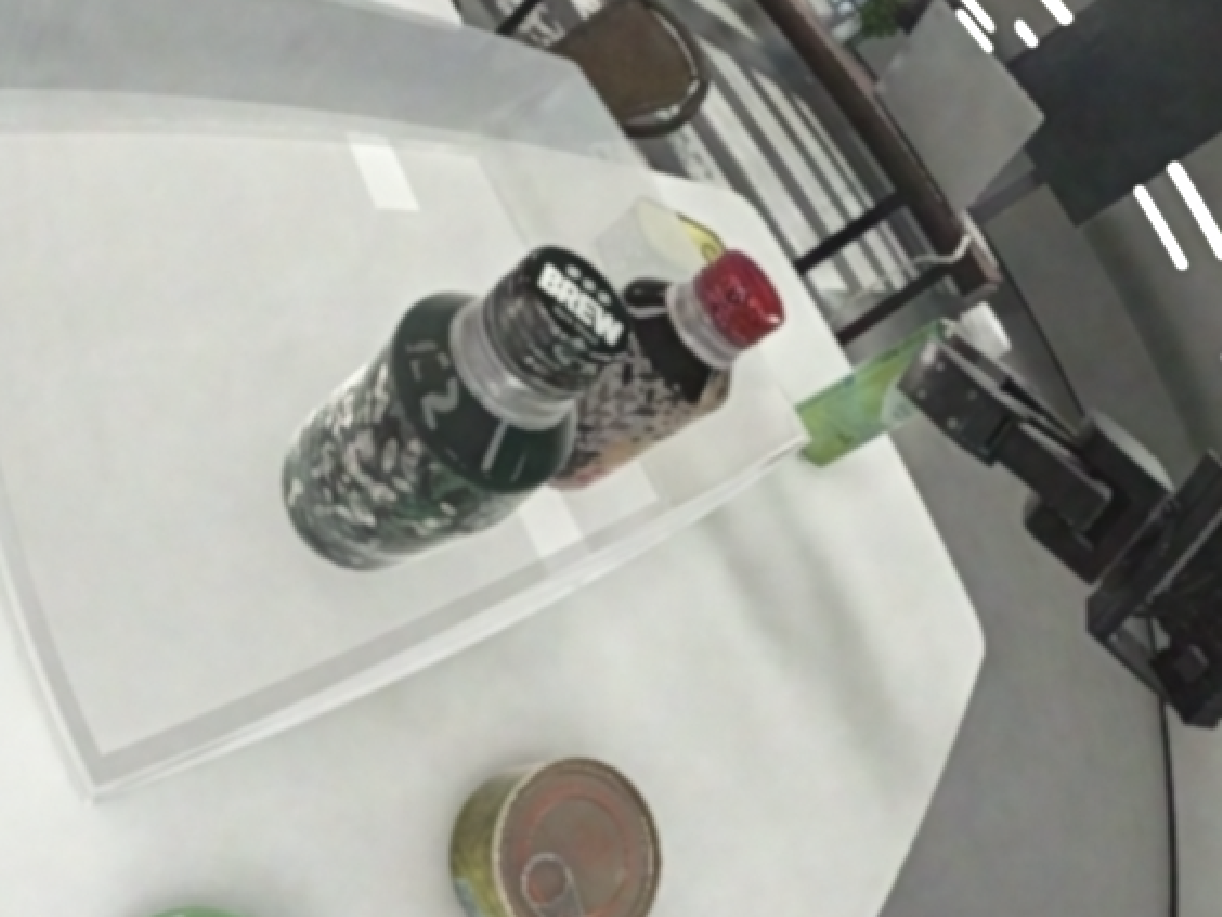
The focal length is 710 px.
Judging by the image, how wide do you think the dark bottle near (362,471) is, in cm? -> around 6.0cm
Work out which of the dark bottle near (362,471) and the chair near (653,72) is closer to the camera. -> the dark bottle
